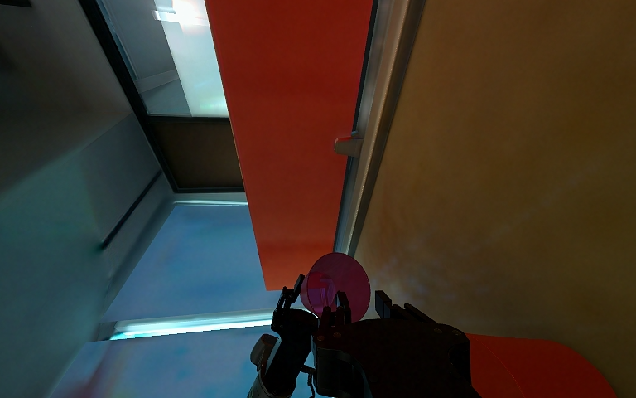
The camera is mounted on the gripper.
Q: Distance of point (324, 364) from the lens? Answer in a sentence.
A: The camera is 0.106 metres from point (324, 364).
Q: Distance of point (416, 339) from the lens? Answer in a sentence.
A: The camera is 0.112 metres from point (416, 339).
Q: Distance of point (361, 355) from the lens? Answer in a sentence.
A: The camera is 0.101 metres from point (361, 355).
